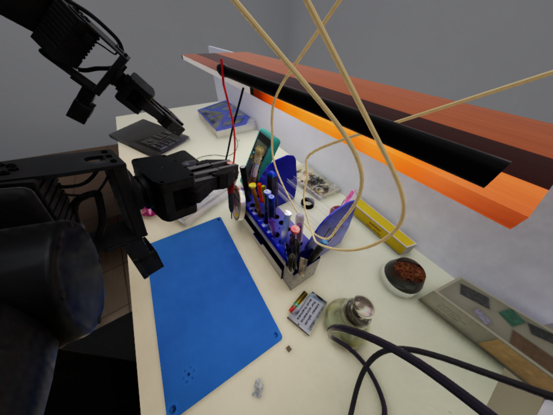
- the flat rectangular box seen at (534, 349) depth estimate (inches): 11
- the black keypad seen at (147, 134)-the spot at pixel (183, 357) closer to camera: spot at pixel (183, 357)
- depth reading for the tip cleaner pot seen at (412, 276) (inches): 14
